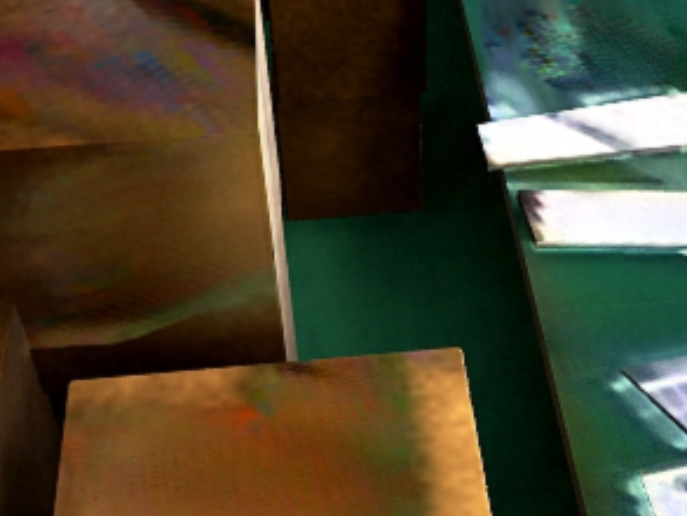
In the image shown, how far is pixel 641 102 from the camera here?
1712 millimetres

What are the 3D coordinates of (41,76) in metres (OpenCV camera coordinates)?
(-0.371, -0.224, 1.649)

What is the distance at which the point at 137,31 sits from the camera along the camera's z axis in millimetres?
1713

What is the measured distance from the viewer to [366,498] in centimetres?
137.0

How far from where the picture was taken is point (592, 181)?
1.617 meters

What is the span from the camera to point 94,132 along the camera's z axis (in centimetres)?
155.9

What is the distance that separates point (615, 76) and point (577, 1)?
0.194m

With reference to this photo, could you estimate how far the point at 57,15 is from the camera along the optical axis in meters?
1.751

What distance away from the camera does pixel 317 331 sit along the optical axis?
2.487 meters

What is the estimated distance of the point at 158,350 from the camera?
5.847ft

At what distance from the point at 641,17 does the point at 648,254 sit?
504 millimetres

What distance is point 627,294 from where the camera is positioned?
1.470m

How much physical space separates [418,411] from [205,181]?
0.386 meters

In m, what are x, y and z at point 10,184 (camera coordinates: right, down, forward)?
(-0.391, -0.087, 1.577)

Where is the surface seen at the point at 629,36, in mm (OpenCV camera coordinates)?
(403, -312, 1847)
